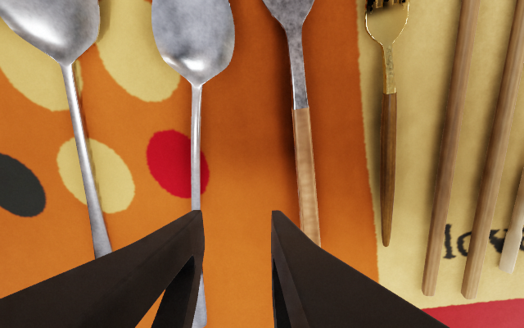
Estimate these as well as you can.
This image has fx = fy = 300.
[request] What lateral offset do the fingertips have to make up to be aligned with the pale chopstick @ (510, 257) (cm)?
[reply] 15.1 to the right
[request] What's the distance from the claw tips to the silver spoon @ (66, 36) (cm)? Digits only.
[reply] 10.4
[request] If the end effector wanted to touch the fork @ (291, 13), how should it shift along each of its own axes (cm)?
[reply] 1.9 to the right / 6.3 up / 5.3 forward
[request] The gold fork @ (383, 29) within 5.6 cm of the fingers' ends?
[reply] No.
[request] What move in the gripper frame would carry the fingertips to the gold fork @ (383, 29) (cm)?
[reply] 5.8 to the right / 5.7 up / 5.6 forward
